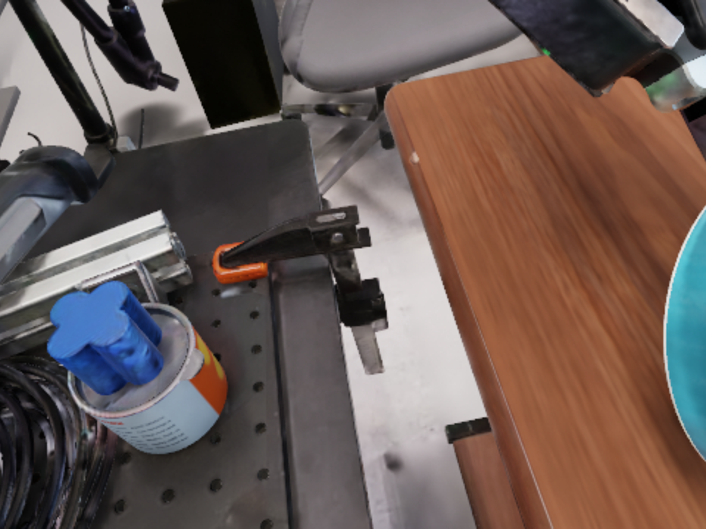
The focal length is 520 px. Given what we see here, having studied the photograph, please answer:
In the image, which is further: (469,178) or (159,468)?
(469,178)

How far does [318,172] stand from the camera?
1531 mm

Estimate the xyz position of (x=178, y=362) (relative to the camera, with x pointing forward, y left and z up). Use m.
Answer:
(0.268, 0.088, -0.050)

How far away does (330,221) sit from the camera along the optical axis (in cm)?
33.6

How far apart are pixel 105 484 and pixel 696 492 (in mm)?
282

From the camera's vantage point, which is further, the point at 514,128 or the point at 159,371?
the point at 514,128

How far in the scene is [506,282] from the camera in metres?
0.29

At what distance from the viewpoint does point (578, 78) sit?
0.552 ft

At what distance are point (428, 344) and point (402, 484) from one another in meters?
0.30

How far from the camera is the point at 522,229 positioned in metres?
0.31

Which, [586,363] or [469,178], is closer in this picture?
[586,363]

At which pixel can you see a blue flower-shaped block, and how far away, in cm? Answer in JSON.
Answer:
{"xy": [87, 334], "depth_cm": 23.8}

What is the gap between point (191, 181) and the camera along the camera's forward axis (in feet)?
1.48

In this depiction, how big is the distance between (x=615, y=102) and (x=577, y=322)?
19.7 cm

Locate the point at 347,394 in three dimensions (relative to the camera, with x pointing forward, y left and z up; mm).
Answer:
(311, 3, -77)

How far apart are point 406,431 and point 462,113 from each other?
2.536 feet

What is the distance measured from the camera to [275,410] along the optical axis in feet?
0.98

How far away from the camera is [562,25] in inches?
6.17
